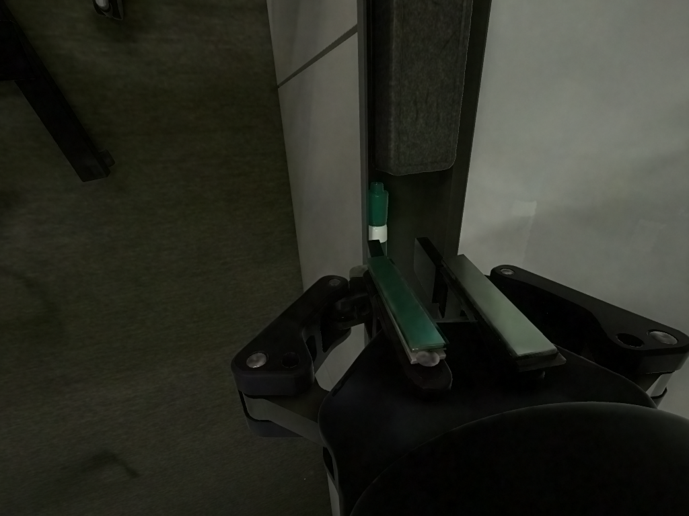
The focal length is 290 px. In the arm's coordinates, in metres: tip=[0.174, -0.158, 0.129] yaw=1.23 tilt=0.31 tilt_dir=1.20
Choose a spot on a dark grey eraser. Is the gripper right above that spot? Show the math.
Dark grey eraser: pixel (414, 29)
Where the gripper would land: (367, 230)
Offset right in the picture ≈ 0.023 m
Offset up in the picture ≈ 0.114 m
Picture right, in the arm's axes = (cos(yaw), sin(yaw)) = (cos(1.23), sin(1.23)) = (0.334, 0.942)
Picture up, in the arm's axes = (-sin(yaw), cos(yaw)) = (-0.942, 0.334)
Move = offset right × picture right + offset up × picture up = 0.023 × (0.334, 0.942) + 0.114 × (-0.942, 0.334) = (-0.100, 0.060) m
New position = tip + move = (0.174, -0.158) + (-0.100, 0.060) = (0.074, -0.098) m
Distance to move = √((-0.100)² + 0.060²) = 0.117 m
Lined up (within 0.02 m)? 0.117 ≥ 0.02, so no
